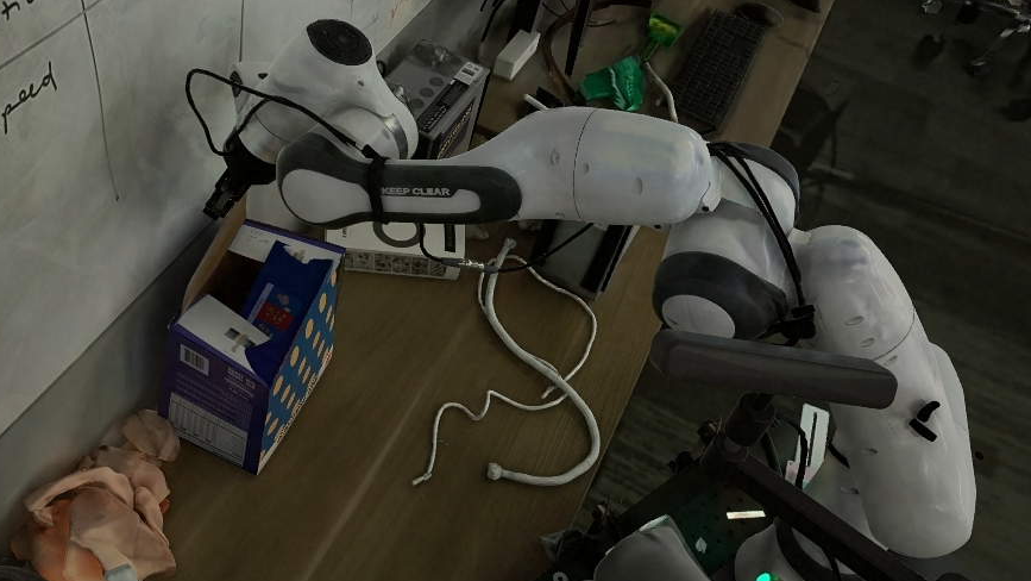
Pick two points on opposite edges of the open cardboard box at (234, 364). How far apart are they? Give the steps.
True size ≈ 34.1 cm
Edges: (190, 444), (307, 235)
Size in pixels = √((307 − 190)² + (444 − 235)²) = 240 px
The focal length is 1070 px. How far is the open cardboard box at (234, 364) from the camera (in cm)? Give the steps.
Depth = focal length × true size / size in pixels = 1070 × 34.1 / 240 = 152.0 cm
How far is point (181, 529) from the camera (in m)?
1.45
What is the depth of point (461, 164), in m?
1.01
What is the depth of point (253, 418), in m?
1.42
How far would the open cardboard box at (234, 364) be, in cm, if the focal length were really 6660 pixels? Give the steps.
Depth = focal length × true size / size in pixels = 6660 × 34.1 / 240 = 946.3 cm
